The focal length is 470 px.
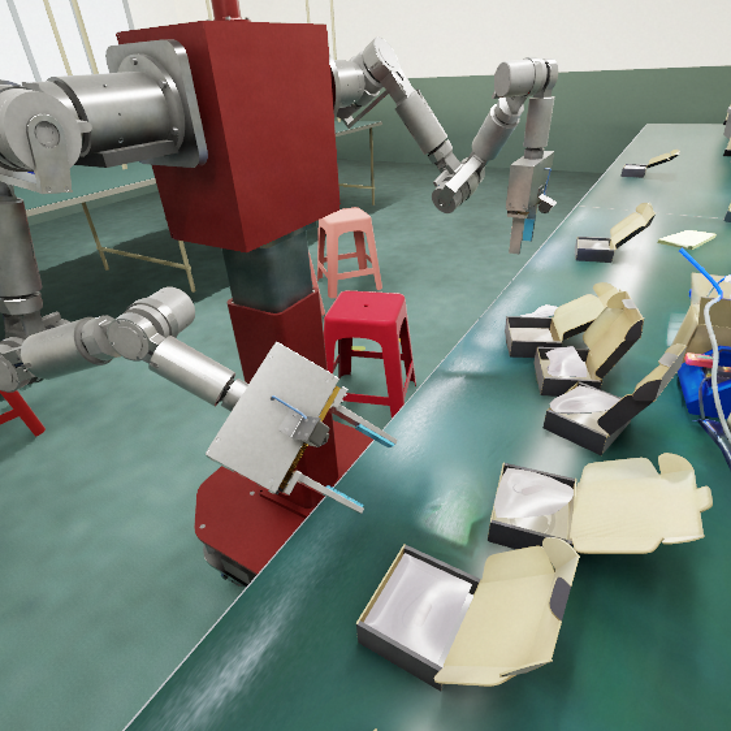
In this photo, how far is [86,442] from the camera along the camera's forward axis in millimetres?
1892

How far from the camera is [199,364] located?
50.4 centimetres

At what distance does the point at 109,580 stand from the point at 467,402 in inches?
48.08

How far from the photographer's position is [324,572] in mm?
534

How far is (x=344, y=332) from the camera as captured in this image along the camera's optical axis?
1.738 metres

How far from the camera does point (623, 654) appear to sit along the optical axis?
17.69 inches

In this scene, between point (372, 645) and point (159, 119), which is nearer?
point (372, 645)

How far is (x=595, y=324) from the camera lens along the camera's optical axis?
831 millimetres

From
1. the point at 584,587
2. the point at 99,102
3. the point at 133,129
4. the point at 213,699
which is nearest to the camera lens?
the point at 213,699

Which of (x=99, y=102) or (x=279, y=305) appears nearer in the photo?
(x=99, y=102)

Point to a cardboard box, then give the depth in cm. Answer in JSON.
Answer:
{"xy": [559, 427], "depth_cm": 70.5}

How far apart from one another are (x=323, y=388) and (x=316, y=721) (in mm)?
312

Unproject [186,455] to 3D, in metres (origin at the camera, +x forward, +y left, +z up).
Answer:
(1.803, 0.689, -0.349)

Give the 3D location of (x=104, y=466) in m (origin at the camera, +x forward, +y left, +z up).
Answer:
(1.772, 0.990, -0.384)

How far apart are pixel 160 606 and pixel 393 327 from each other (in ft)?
3.682

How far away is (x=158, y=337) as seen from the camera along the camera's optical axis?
510 millimetres

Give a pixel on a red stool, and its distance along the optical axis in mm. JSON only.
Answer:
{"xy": [385, 327], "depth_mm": 1691}

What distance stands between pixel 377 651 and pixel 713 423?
1.970 feet

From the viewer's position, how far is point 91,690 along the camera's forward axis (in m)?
1.114
